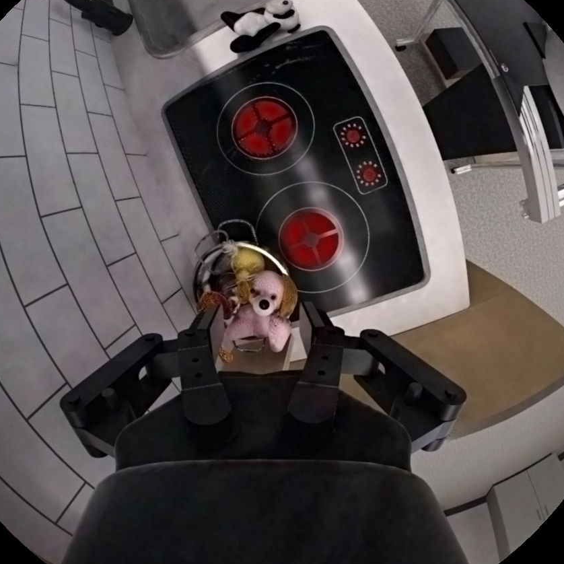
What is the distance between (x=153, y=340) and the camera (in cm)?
10.2

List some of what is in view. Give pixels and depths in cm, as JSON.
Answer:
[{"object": "yellow toy", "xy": [241, 263], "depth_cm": 20.8}]

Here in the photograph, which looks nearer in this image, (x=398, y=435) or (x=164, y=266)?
(x=398, y=435)

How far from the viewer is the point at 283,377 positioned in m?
0.08

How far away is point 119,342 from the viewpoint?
0.15 meters

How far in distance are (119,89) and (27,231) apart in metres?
0.22

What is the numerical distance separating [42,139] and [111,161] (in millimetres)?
75

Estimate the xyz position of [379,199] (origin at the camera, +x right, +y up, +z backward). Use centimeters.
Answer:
(8.8, 7.2, -20.8)

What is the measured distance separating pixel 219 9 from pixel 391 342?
41.5cm

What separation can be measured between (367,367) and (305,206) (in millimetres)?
156

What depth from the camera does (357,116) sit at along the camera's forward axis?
183 millimetres

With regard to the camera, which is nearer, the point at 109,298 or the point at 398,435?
the point at 398,435

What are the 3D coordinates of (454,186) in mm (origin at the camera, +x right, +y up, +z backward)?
(643, 345, -747)

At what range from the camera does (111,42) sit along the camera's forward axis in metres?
0.17

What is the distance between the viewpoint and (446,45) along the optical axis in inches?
16.20

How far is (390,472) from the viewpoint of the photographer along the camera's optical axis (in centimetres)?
2.7

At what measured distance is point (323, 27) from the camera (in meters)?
0.15

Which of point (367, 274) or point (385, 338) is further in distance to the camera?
point (367, 274)
